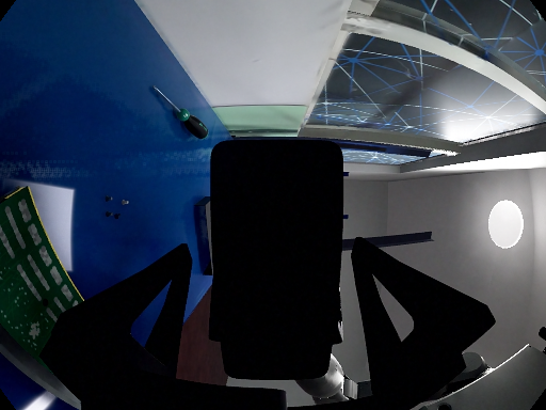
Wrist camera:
Question: In terms of distance to the camera, which is greater: the phone @ (x=288, y=182) or the green handled screwdriver @ (x=194, y=125)?
Answer: the green handled screwdriver

Question: I want to know how far the surface at (x=238, y=376) is from the camera.
Answer: about 132mm

Question: Which sits in front relative to the camera, the surface at (x=372, y=287) or the surface at (x=229, y=255)?
Answer: the surface at (x=372, y=287)

Question: how far away is the green handled screwdriver @ (x=194, y=125) from the phone @ (x=288, y=182)
Answer: about 255mm

